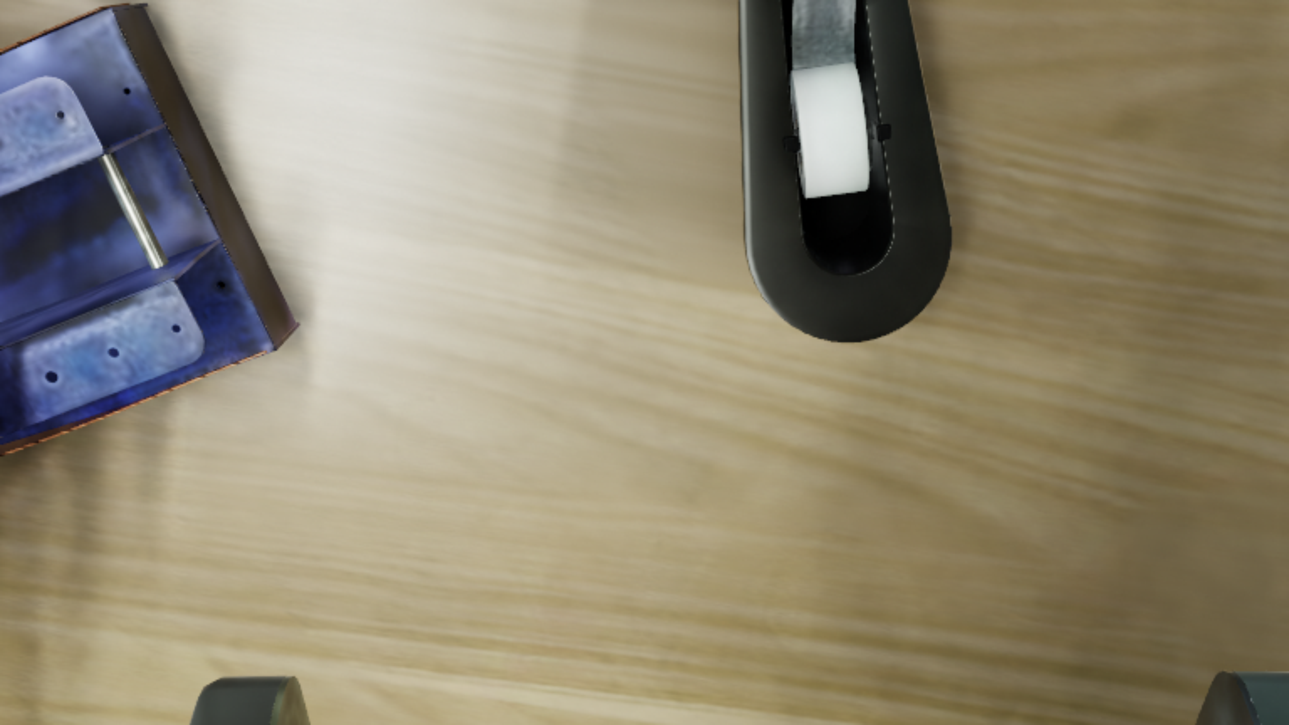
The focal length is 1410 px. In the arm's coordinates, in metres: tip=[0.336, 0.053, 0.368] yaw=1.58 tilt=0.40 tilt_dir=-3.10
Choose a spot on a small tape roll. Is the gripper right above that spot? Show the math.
Small tape roll: pixel (829, 151)
Spot straight below the gripper: (687, 95)
Offset right in the picture: about 0.042 m
Offset up in the picture: about -0.008 m
Picture right, in the arm's axes = (cos(yaw), sin(yaw)) = (cos(1.58), sin(1.58)) = (-0.009, 1.000)
Picture up, in the arm's axes = (-sin(yaw), cos(yaw)) = (-1.000, -0.009)
Move = offset right * picture right + offset up * picture up = 0.042 * (-0.009, 1.000) + (-0.008) * (-1.000, -0.009) = (0.008, 0.042) m
Goal = tip + move = (0.336, 0.053) + (0.008, 0.042) = (0.344, 0.095) m
Length of the move = sqrt(0.008^2 + 0.042^2) = 0.043 m
Lined up (within 0.02 m)? 0.043 >= 0.02, so no
